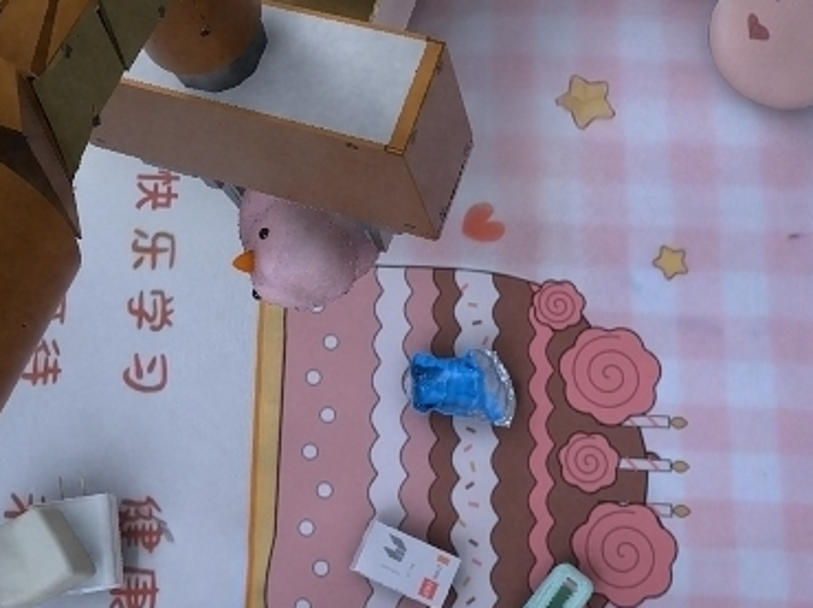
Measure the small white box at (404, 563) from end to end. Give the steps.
True span ≈ 5.2 cm
Edges: (360, 543), (450, 585)
Apparent span = sqrt((450 - 360)^2 + (585 - 543)^2) = 99 px
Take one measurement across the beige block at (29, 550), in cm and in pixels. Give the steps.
True span ≈ 4.6 cm
Edges: (13, 520), (54, 598)
Apparent span = sqrt((54 - 13)^2 + (598 - 520)^2) = 88 px
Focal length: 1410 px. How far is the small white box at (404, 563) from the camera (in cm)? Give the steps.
Depth = focal length * true span / apparent span = 1410 * 5.2 / 99 = 74.1 cm
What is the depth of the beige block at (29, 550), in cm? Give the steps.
Depth = focal length * true span / apparent span = 1410 * 4.6 / 88 = 73.7 cm
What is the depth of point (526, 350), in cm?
79.4
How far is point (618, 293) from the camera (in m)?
0.801
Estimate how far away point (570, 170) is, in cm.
82.4
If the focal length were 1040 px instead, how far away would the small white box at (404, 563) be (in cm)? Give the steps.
Depth = focal length * true span / apparent span = 1040 * 5.2 / 99 = 54.6 cm
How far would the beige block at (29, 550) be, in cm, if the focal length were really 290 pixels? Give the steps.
Depth = focal length * true span / apparent span = 290 * 4.6 / 88 = 15.2 cm
